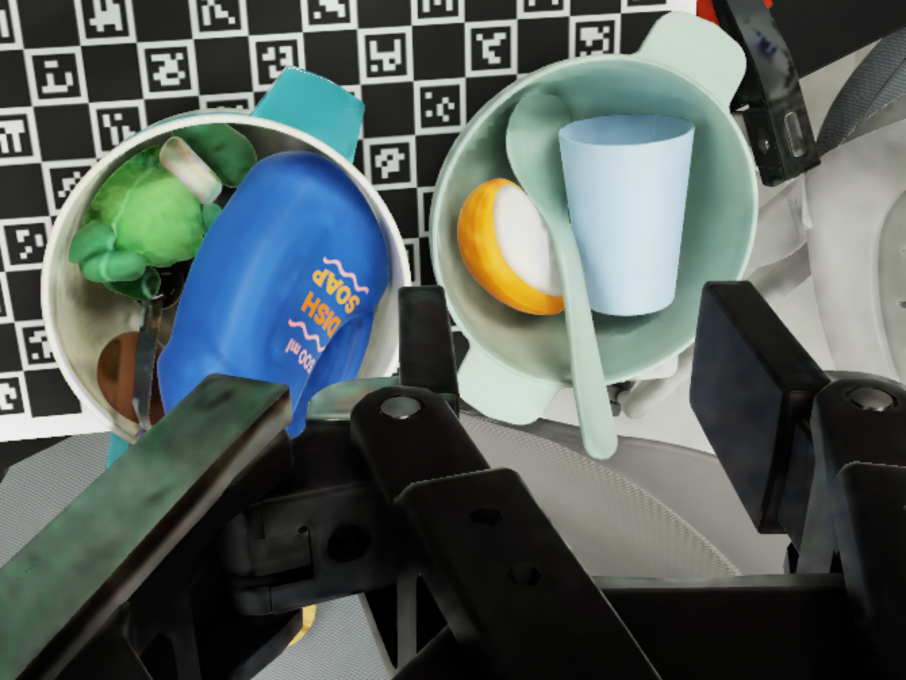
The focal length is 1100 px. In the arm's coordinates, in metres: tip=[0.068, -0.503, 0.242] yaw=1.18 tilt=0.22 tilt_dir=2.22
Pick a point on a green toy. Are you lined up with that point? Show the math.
Green toy: at (153, 215)
Going straight down, the gripper lands at: (387, 175)
Error right in the image ≈ -0.087 m
Error up in the image ≈ -0.008 m
Image right, in the arm's axes = (cos(yaw), sin(yaw)) = (cos(1.18), sin(1.18)) = (0.381, 0.925)
Image up, in the arm's axes = (-sin(yaw), cos(yaw)) = (-0.925, 0.381)
Move = error right * image right + error up * image up = -0.087 * (0.381, 0.925) + (-0.008) * (-0.925, 0.381) = (-0.026, -0.084) m
New position = tip + move = (0.068, -0.503) + (-0.026, -0.084) = (0.042, -0.587) m
Length of the move = sqrt((-0.026)^2 + (-0.084)^2) = 0.088 m
Lined up (within 0.02 m)? 0.088 >= 0.02, so no
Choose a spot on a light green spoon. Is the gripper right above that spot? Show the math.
Light green spoon: at (538, 161)
Going straight down, the gripper lands at: (387, 175)
Error right in the image ≈ 0.056 m
Error up in the image ≈ 0.005 m
Image right, in the arm's axes = (cos(yaw), sin(yaw)) = (cos(1.18), sin(1.18)) = (0.381, 0.925)
Image up, in the arm's axes = (-sin(yaw), cos(yaw)) = (-0.925, 0.381)
Move = error right * image right + error up * image up = 0.056 * (0.381, 0.925) + 0.005 * (-0.925, 0.381) = (0.017, 0.054) m
New position = tip + move = (0.068, -0.503) + (0.017, 0.054) = (0.085, -0.449) m
Length of the move = sqrt(0.017^2 + 0.054^2) = 0.057 m
Lined up (within 0.02 m)? 0.057 >= 0.02, so no
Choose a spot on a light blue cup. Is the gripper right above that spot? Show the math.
Light blue cup: at (624, 172)
Going straight down, the gripper lands at: (387, 175)
Error right in the image ≈ 0.077 m
Error up in the image ≈ 0.004 m
Image right, in the arm's axes = (cos(yaw), sin(yaw)) = (cos(1.18), sin(1.18)) = (0.381, 0.925)
Image up, in the arm's axes = (-sin(yaw), cos(yaw)) = (-0.925, 0.381)
Move = error right * image right + error up * image up = 0.077 * (0.381, 0.925) + 0.004 * (-0.925, 0.381) = (0.026, 0.073) m
New position = tip + move = (0.068, -0.503) + (0.026, 0.073) = (0.094, -0.430) m
Length of the move = sqrt(0.026^2 + 0.073^2) = 0.077 m
Lined up (within 0.02 m)? 0.077 >= 0.02, so no
